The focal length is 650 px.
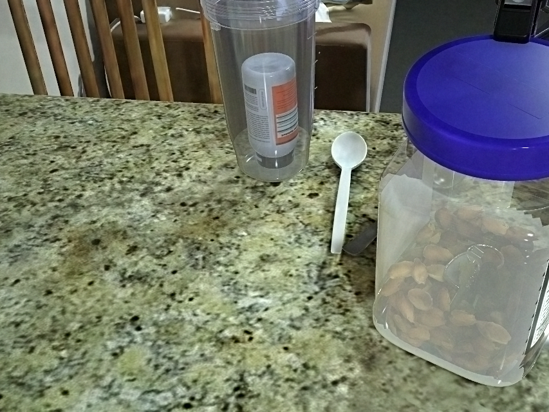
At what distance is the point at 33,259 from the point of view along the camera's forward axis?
0.570 m

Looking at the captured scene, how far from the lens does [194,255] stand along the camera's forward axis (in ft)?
1.836

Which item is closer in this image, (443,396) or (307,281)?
(443,396)

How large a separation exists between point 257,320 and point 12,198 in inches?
11.89

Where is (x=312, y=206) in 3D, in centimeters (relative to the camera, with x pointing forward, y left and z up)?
(60.4, -3.5, 0.0)

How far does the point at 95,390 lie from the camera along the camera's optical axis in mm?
455

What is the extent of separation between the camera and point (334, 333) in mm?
481

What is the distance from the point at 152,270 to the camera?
1.801 ft

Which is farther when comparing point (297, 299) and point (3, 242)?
point (3, 242)

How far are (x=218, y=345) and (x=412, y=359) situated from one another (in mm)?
141

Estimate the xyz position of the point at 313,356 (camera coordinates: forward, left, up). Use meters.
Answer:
(0.465, -0.028, -0.108)

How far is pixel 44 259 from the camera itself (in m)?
0.569

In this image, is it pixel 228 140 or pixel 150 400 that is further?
pixel 228 140

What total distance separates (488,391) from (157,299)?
0.847 ft

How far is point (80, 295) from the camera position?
1.741ft

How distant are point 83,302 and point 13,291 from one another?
0.064 m

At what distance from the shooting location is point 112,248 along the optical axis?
1.884ft
